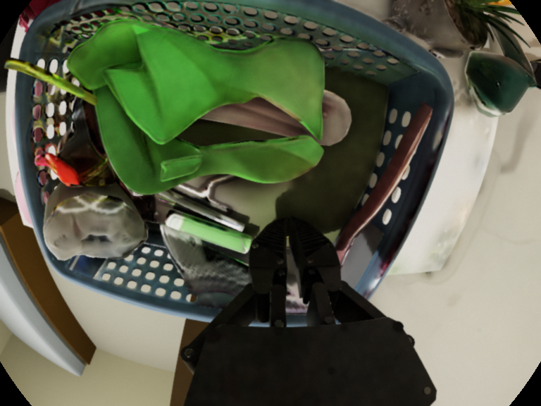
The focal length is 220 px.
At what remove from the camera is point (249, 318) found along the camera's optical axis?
0.106m

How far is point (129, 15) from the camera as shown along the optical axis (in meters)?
0.071

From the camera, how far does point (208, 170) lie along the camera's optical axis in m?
0.114

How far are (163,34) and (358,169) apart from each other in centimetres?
14.8

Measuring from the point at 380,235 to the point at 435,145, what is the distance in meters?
0.071

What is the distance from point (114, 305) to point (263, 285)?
1710 mm

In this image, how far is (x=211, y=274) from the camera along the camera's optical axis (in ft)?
0.544

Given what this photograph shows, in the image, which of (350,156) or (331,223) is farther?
(331,223)

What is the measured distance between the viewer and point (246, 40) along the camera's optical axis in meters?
0.108

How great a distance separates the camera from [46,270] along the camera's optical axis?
3.167 feet

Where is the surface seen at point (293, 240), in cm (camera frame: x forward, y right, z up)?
(15.9, 1.7, -2.8)

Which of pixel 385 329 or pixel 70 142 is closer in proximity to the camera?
pixel 385 329

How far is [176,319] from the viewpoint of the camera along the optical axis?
4.048 ft

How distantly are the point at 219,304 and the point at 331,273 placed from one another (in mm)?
92

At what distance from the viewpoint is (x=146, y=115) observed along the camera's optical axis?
7.9cm

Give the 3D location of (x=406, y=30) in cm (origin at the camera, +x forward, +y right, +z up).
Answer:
(11.4, 11.5, 14.5)

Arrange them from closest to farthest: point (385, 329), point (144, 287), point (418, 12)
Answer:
1. point (385, 329)
2. point (418, 12)
3. point (144, 287)
